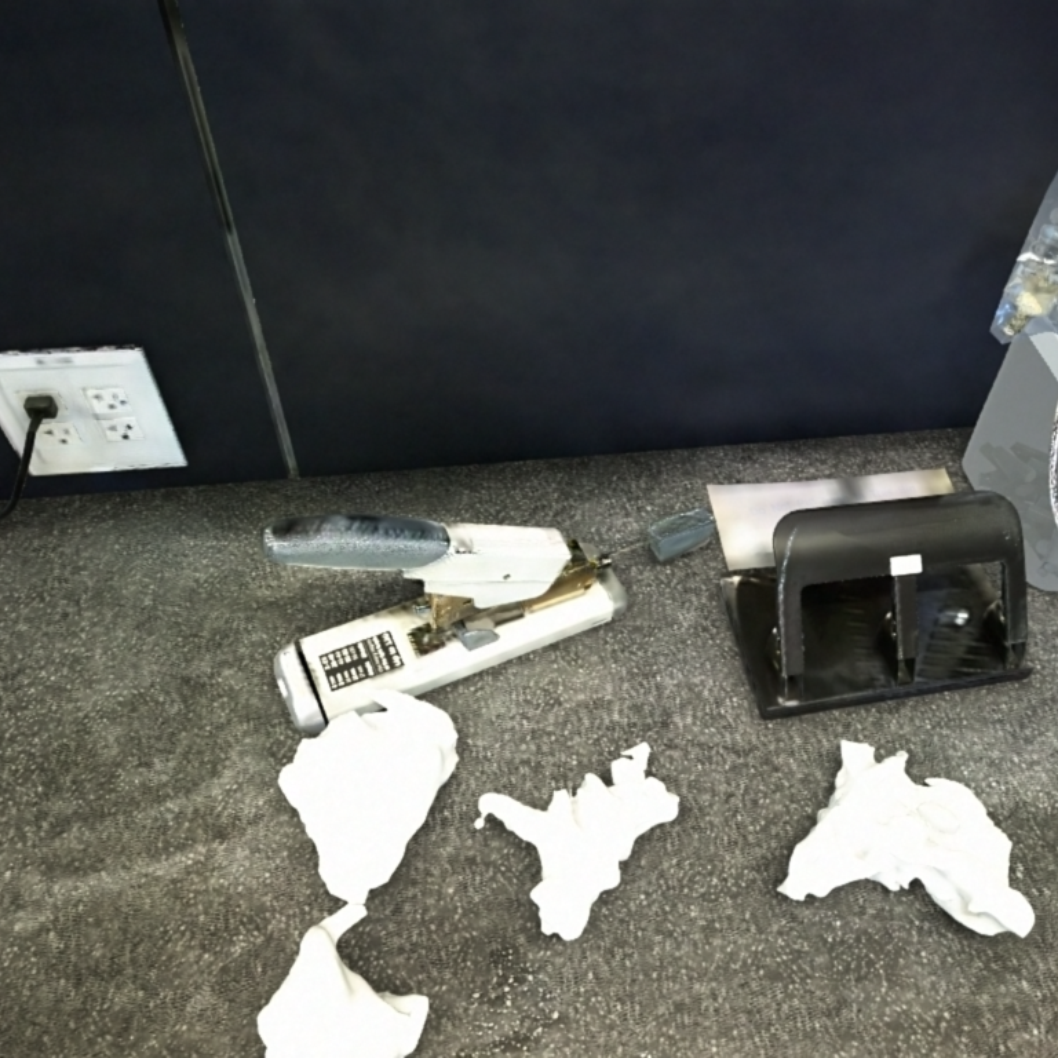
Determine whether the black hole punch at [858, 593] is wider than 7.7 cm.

Yes

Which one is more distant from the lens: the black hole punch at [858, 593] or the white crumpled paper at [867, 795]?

The black hole punch

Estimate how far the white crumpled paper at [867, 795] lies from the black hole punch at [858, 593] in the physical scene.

~21.8 cm

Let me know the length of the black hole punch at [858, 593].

~26.8 cm

